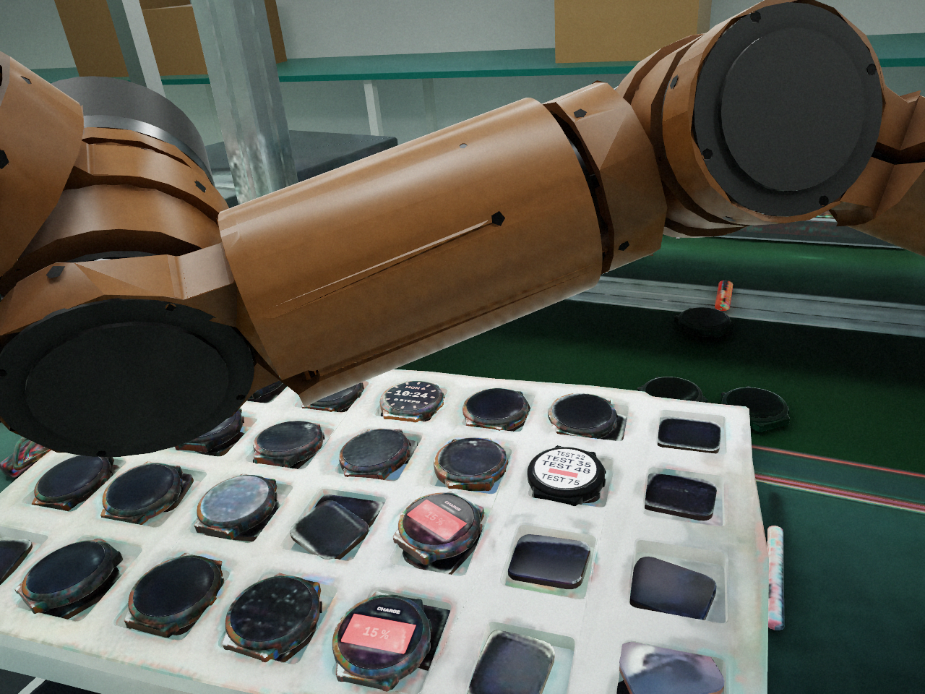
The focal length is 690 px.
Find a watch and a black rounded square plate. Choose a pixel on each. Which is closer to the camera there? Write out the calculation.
Watch: pixel (385, 648), depth ≈ 37.1 cm
Black rounded square plate: pixel (338, 531), depth ≈ 45.7 cm
Depths: 37.1 < 45.7
Closer: watch
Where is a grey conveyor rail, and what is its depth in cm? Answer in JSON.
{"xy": [851, 314], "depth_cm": 75.9}
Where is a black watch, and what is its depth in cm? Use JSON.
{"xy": [175, 605], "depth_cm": 41.1}
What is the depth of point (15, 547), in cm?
48.6
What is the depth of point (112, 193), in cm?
27.4
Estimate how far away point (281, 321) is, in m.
0.245
